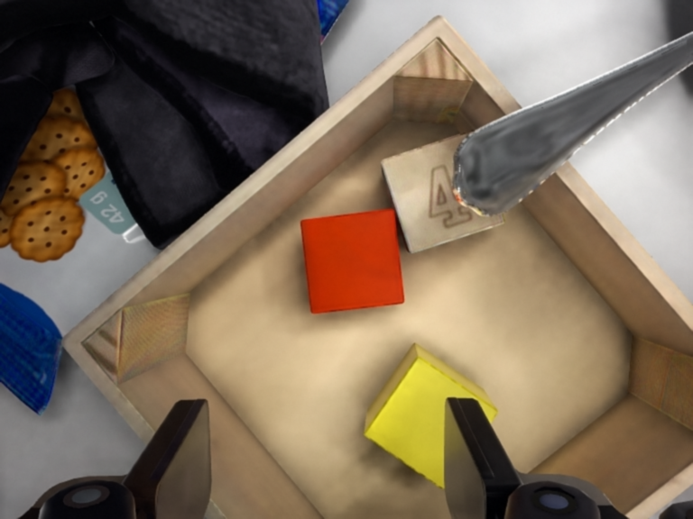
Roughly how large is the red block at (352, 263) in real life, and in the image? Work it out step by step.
True size ≈ 2.8 cm
Edge pixels: (346, 214), (358, 308)
Size in the image = √((358 − 346)² + (308 − 214)²) = 95 px
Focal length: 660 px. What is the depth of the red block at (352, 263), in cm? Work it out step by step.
Depth = focal length × true size / size in the image = 660 × 2.8 / 95 = 19.5 cm
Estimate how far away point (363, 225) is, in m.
0.196
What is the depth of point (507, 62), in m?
0.223
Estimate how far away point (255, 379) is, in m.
0.228
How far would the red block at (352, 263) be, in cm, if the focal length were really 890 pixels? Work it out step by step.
Depth = focal length × true size / size in the image = 890 × 2.8 / 95 = 26.2 cm
